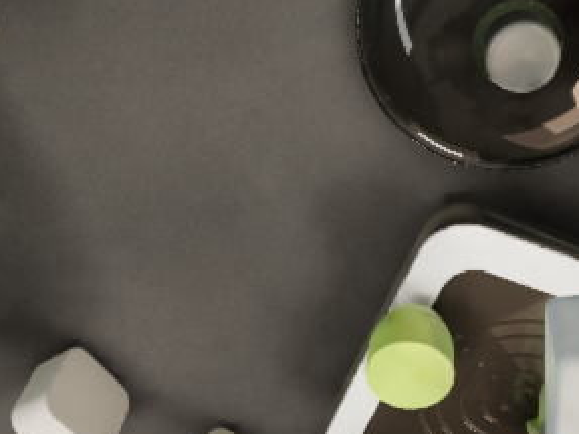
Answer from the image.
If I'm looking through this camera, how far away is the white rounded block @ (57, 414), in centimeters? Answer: 37.1 cm.
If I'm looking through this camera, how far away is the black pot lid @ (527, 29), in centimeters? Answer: 25.9 cm.
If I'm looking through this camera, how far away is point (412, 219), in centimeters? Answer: 34.4 cm.
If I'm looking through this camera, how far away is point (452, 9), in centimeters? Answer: 27.4 cm.
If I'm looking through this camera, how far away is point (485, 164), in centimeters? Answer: 31.0 cm.
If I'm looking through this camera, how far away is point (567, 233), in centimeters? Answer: 33.8 cm.
